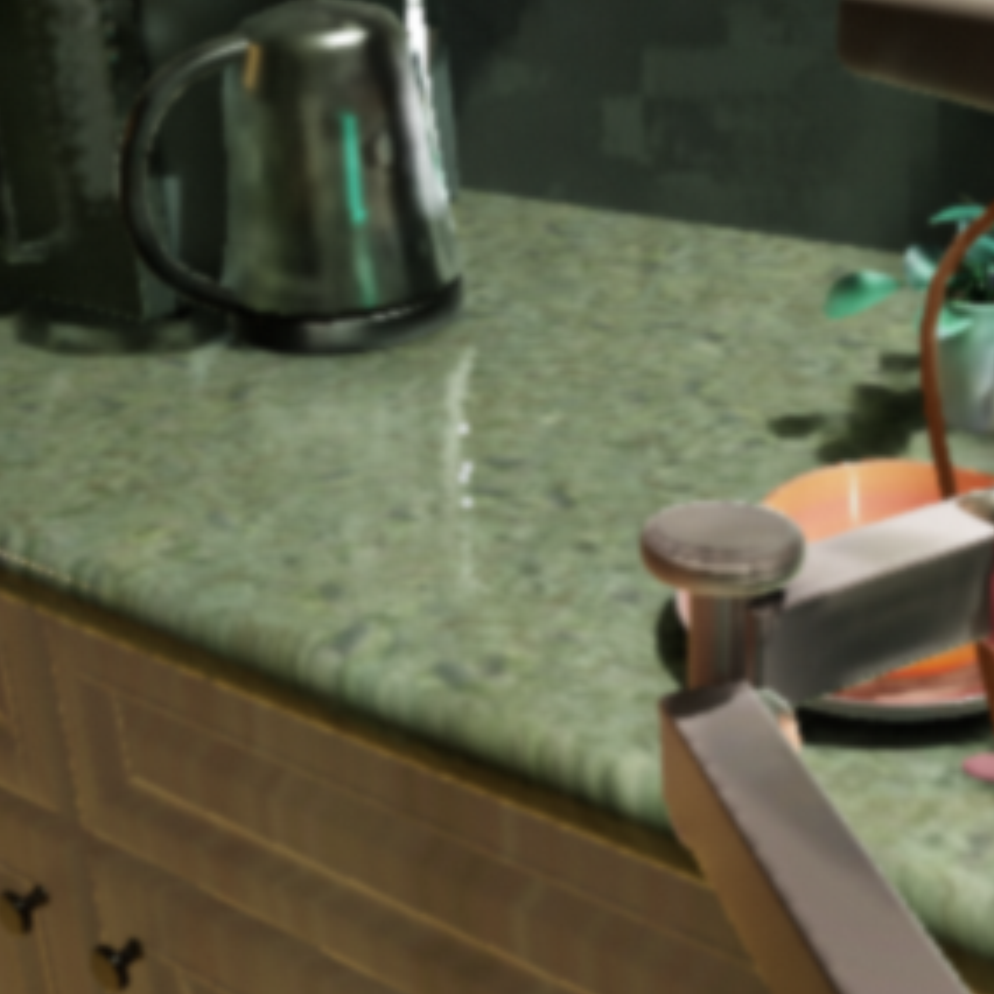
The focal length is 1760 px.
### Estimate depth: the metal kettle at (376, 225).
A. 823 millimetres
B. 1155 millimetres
B.

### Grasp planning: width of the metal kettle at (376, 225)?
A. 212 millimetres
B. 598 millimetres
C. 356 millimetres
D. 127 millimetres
A.

